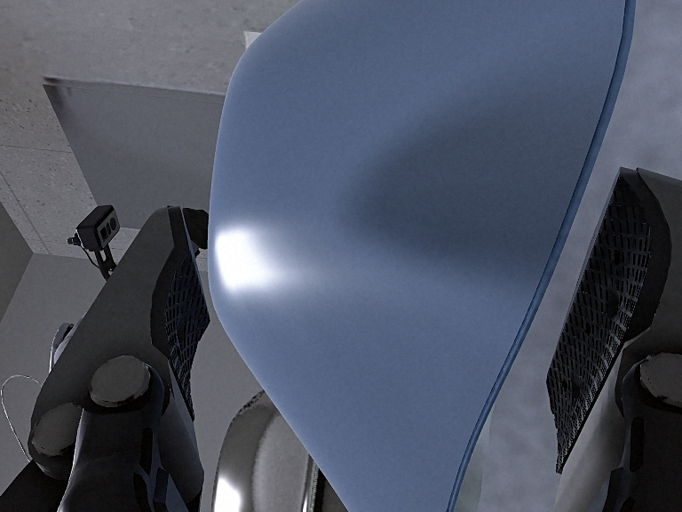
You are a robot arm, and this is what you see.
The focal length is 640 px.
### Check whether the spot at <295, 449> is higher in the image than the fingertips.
No.

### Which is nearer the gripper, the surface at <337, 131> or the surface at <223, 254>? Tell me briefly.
Nearer: the surface at <337, 131>

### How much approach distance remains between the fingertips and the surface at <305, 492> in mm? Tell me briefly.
About 6 mm.

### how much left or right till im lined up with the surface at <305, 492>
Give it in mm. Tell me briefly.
24 mm to the left, more or less.

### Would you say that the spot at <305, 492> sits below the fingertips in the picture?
Yes.

